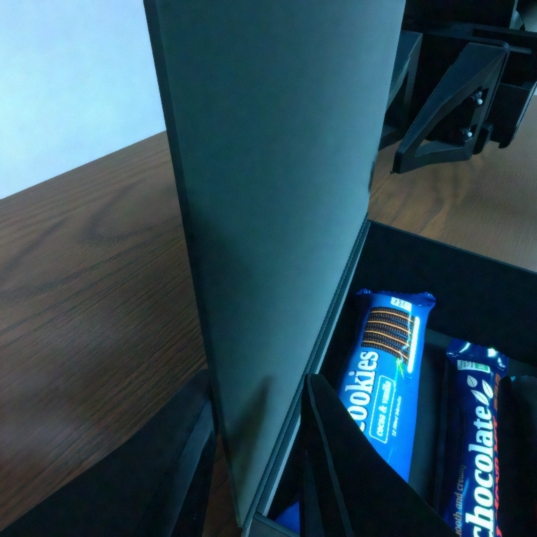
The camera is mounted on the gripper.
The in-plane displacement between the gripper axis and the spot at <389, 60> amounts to fifty-three millimetres to the right and seventy-two millimetres up.
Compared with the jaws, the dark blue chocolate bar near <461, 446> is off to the right.
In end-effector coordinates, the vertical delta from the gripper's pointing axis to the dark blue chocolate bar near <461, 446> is one hundred seventeen millimetres down.
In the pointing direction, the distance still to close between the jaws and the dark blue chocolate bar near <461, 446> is seventy-seven millimetres.
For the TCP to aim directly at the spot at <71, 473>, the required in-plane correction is one hundred four millimetres to the left and one hundred twenty-one millimetres down.
